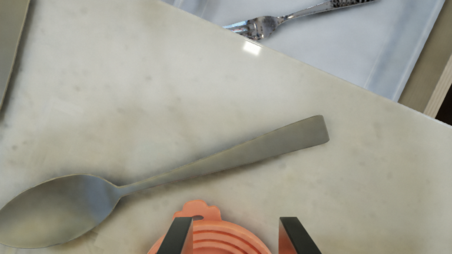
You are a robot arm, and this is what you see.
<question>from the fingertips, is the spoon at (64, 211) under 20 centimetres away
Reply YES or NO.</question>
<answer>YES</answer>
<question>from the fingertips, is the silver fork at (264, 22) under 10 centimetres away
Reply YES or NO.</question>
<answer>NO</answer>
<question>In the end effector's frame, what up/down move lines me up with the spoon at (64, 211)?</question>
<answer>down by 1.0 centimetres</answer>
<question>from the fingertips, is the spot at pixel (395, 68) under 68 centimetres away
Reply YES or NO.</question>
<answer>YES</answer>
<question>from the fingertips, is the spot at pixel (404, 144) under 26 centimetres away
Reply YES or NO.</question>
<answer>YES</answer>
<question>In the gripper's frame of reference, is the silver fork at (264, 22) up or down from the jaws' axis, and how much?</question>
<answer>up by 15.7 centimetres</answer>
